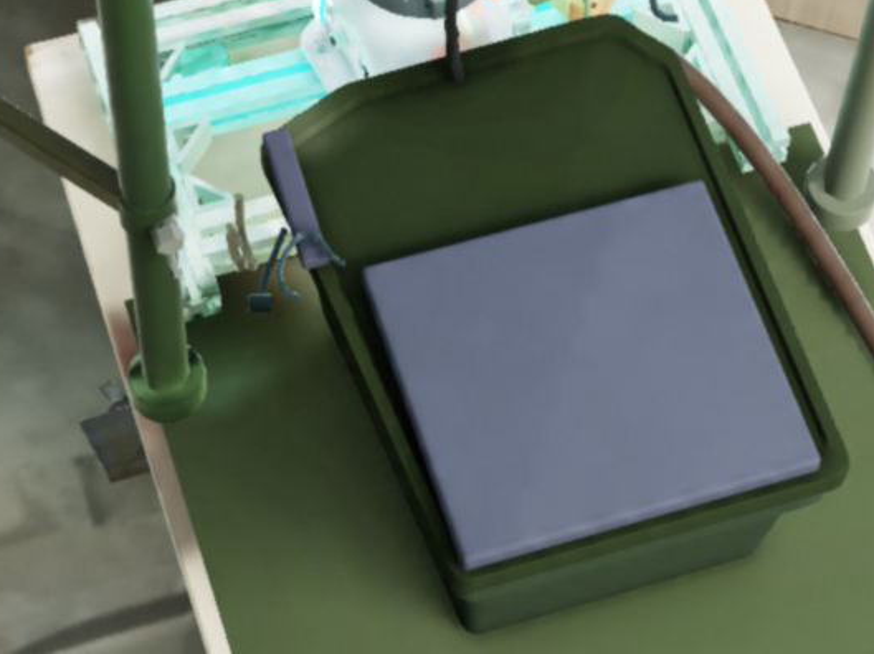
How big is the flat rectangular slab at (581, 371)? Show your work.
Real span: about 26.0 cm
Edge pixels: (411, 420), (761, 320)
Span in the image = sqrt((761 - 411)^2 + (420 - 320)^2) = 364 px
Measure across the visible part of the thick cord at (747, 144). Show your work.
Real span: about 23.4 cm
Edge pixels: (687, 59), (855, 298)
Span in the image = sqrt((855 - 687)^2 + (298 - 59)^2) = 292 px
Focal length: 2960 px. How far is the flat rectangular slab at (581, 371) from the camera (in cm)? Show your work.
Depth = focal length * real span / span in the image = 2960 * 26.0 / 364 = 211.4 cm
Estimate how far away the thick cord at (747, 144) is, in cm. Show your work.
Depth = focal length * real span / span in the image = 2960 * 23.4 / 292 = 237.2 cm
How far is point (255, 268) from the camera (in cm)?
229.7
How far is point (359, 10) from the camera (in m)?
2.305
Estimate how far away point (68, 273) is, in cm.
316.4
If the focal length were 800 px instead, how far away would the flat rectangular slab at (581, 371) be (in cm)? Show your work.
Depth = focal length * real span / span in the image = 800 * 26.0 / 364 = 57.1 cm
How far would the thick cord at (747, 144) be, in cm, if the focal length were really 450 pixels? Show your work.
Depth = focal length * real span / span in the image = 450 * 23.4 / 292 = 36.1 cm
